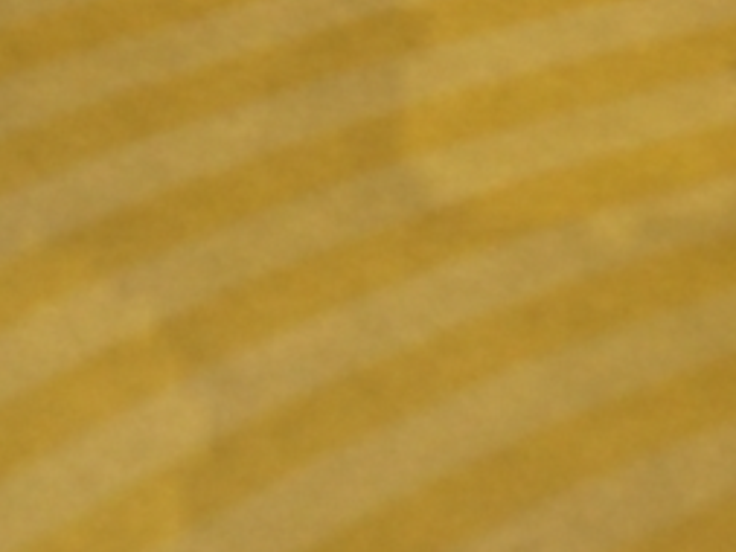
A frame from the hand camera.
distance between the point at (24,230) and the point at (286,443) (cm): 2
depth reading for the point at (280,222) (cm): 13
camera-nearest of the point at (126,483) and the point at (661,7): point at (126,483)
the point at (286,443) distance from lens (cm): 12
